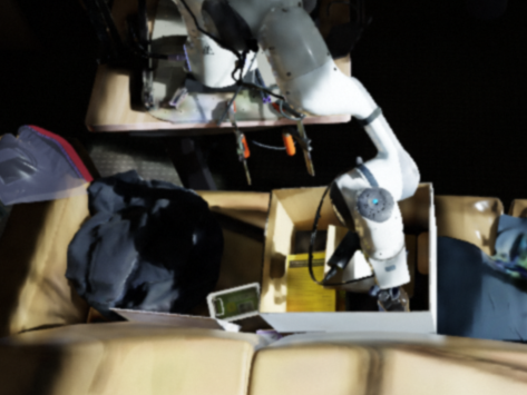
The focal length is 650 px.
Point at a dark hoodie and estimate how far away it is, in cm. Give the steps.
Pixel: (168, 235)
Edge pixels: (77, 230), (219, 276)
Size in pixels = √((219 − 77)² + (276 − 230)²) = 149 px
True size ≈ 39.1 cm
Distance = focal length × true size ÷ size in pixels = 650 × 39.1 ÷ 149 = 170.6 cm
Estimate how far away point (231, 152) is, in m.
2.557
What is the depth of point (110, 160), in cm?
256.1
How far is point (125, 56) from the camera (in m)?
1.780
